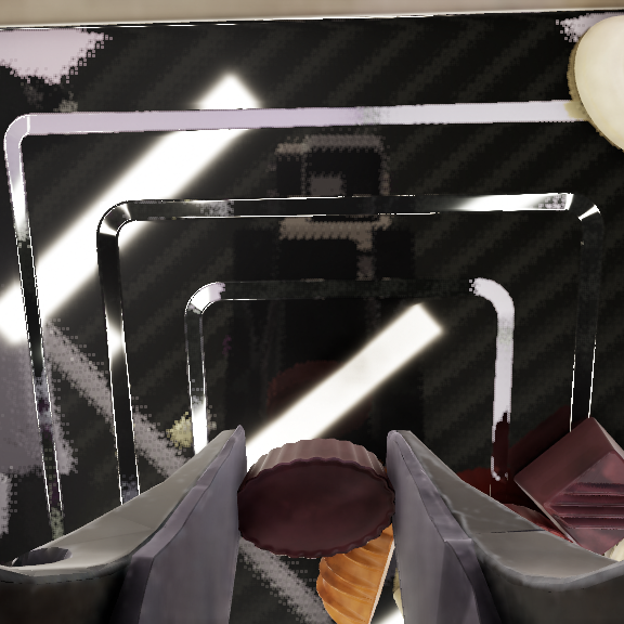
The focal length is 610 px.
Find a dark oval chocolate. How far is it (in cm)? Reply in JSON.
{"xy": [339, 484], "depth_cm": 13.5}
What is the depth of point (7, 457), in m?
0.177
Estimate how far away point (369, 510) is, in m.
0.136
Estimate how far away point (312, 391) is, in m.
0.169
